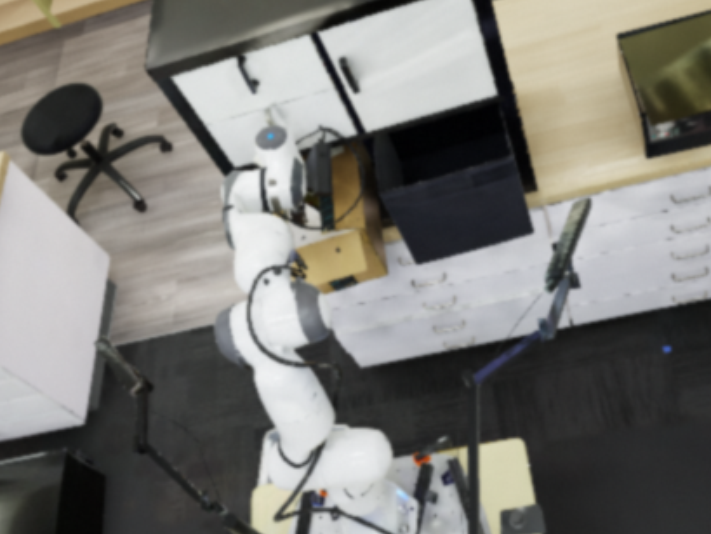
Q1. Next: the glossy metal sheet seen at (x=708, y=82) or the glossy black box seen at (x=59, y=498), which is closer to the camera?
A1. glossy metal sheet

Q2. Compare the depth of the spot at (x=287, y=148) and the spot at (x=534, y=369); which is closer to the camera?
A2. spot at (x=287, y=148)

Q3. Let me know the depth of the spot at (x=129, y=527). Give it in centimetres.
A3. 311

